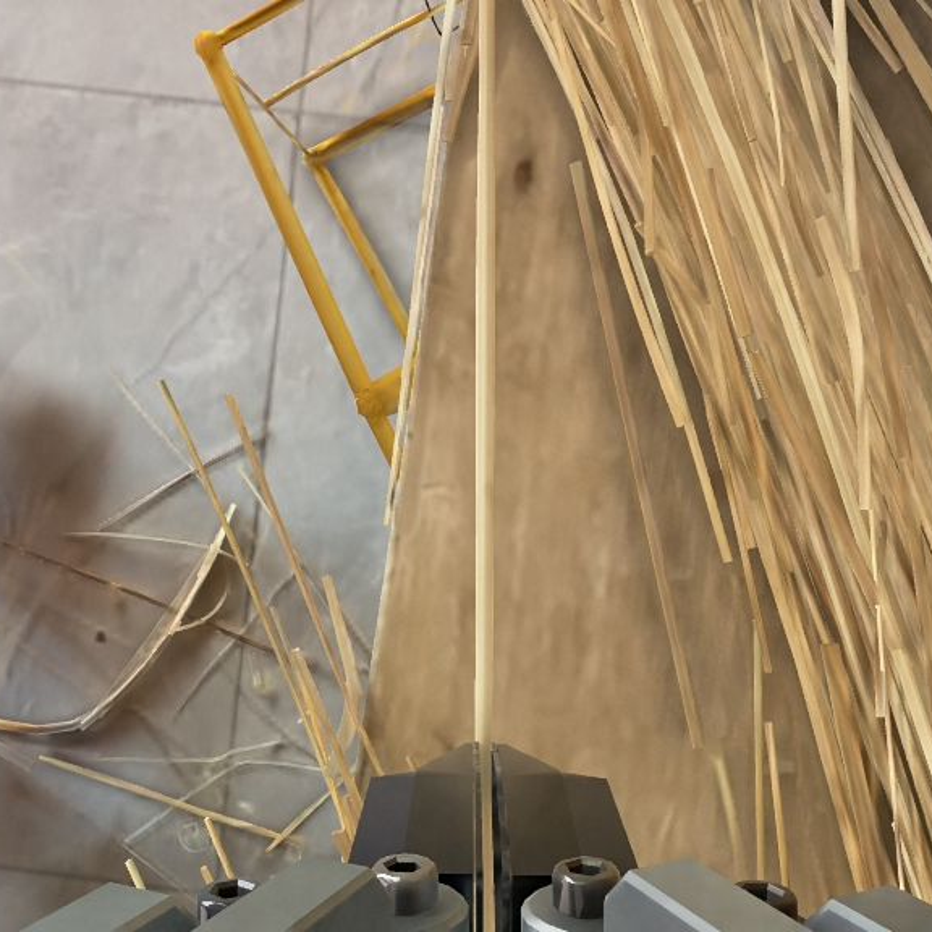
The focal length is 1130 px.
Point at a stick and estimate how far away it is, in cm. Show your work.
Position in the image: (272, 635)
Edges: (162, 380), (325, 765)
Size in pixels = sqrt((325 - 162)^2 + (765 - 380)^2) = 418 px
Actual size: about 11.1 cm
Distance = focal length * actual size / size in pixels = 1130 * 11.1 / 418 = 30.0 cm
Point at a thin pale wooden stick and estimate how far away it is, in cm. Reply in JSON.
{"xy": [486, 518], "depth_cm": 15.3}
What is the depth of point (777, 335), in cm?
28.8
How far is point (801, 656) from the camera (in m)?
0.30
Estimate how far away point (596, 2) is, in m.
0.28
